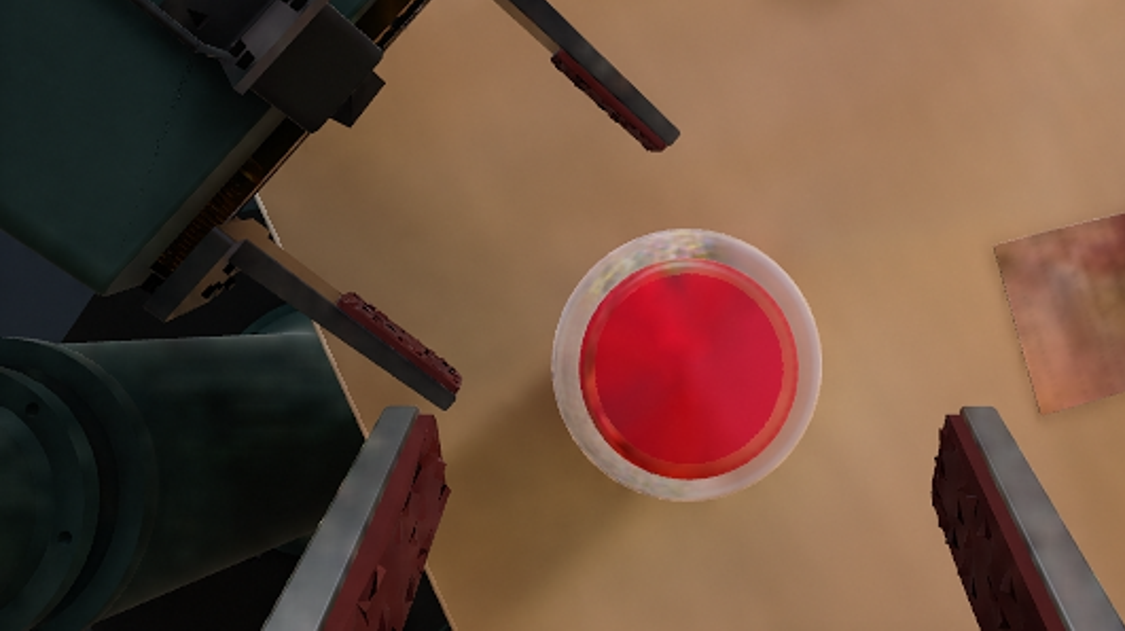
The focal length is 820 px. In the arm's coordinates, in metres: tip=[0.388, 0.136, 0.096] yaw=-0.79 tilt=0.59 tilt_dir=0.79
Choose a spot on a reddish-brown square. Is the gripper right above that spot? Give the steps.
Reddish-brown square: at (1111, 269)
Where the gripper would land: (688, 440)
Offset right in the picture ≈ 0.173 m
Offset up in the picture ≈ 0.048 m
Picture right, in the arm's axes = (cos(yaw), sin(yaw)) = (cos(-0.79), sin(-0.79)) = (0.704, -0.710)
Picture up, in the arm's axes = (-sin(yaw), cos(yaw)) = (0.710, 0.704)
Move = offset right × picture right + offset up × picture up = 0.173 × (0.704, -0.710) + 0.048 × (0.710, 0.704) = (0.156, -0.089) m
Target = tip + move = (0.388, 0.136) + (0.156, -0.089) = (0.544, 0.047) m
Distance to move = √(0.156² + (-0.089)²) = 0.180 m
Lined up (within 0.02 m)? 0.180 ≥ 0.02, so no
